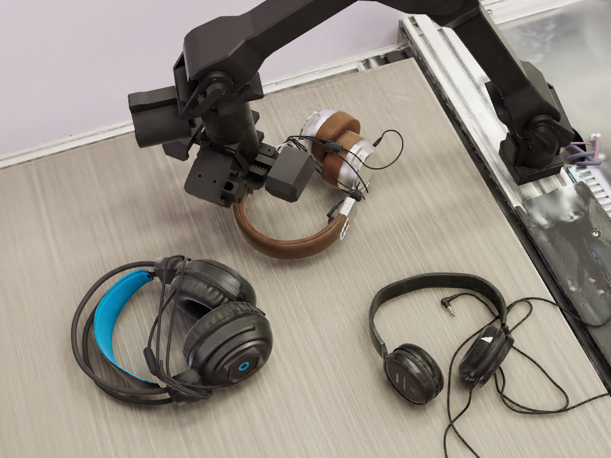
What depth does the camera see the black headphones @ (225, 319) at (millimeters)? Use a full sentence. The depth of the black headphones @ (225, 319) is 1054 millimeters.
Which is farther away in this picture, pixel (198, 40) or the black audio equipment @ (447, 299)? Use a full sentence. Comparing pixel (198, 40) with the black audio equipment @ (447, 299), the object at greater depth is the black audio equipment @ (447, 299).
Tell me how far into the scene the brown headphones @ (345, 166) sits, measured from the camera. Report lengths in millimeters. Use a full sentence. The estimated depth of the brown headphones @ (345, 166) from the camera is 1201 millimeters.
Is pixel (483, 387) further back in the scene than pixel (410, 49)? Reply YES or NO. NO
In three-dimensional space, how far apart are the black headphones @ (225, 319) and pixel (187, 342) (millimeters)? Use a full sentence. The estimated distance from pixel (187, 342) to the black headphones @ (225, 319) is 52 millimeters.
